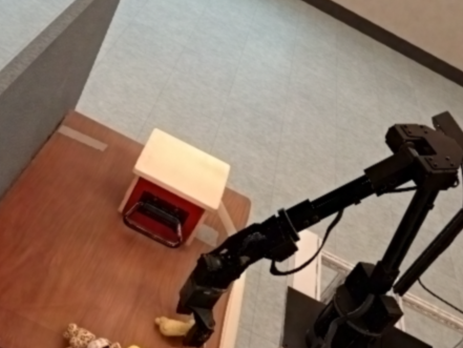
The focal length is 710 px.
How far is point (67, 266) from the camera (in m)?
1.047
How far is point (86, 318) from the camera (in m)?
0.987
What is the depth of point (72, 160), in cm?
125.0
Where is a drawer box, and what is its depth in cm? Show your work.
Position in the image: (171, 162)
Edges: (133, 168), (217, 210)
Apparent span = √((217 - 133)² + (210 - 168)²) = 94 px
Physical span ≈ 15.1 cm
Depth = focal length × physical span / apparent span = 710 × 15.1 / 94 = 114.1 cm
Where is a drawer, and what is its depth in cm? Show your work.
Position in the image: (143, 204)
Edges: (129, 199), (191, 230)
Apparent span = √((191 - 129)² + (230 - 199)²) = 69 px
Physical span ≈ 11.6 cm
Depth = focal length × physical span / apparent span = 710 × 11.6 / 69 = 119.4 cm
